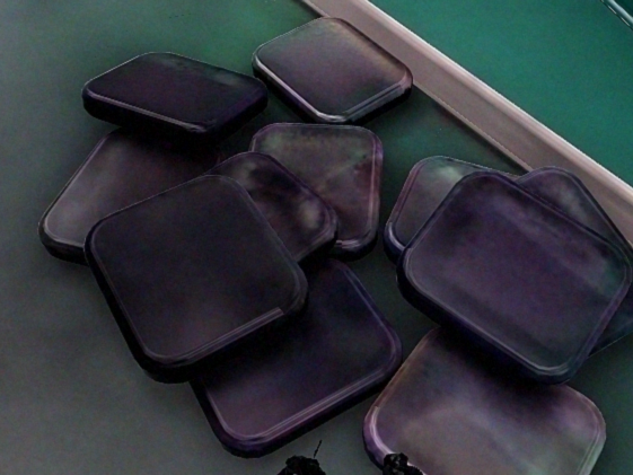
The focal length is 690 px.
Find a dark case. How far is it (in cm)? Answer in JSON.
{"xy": [223, 270], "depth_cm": 14.6}
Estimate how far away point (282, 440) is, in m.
0.145
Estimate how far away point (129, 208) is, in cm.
15.5
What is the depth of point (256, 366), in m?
0.152
